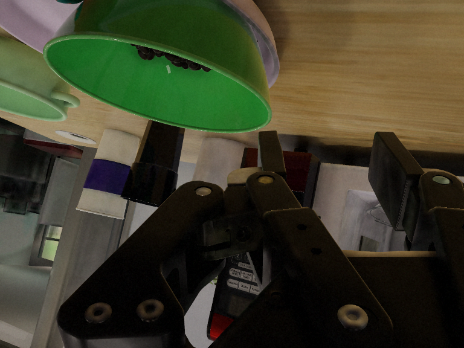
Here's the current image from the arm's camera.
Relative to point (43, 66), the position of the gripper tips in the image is lower.
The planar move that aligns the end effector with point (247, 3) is 29 mm left and 38 mm up.
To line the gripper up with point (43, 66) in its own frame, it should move 251 mm left and 52 mm down.
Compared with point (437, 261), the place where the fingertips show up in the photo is higher.
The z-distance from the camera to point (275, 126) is 559 mm.
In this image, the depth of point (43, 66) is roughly 474 mm.
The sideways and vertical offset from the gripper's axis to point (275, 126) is 13 mm right and 143 mm down.
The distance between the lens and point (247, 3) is 271 mm.
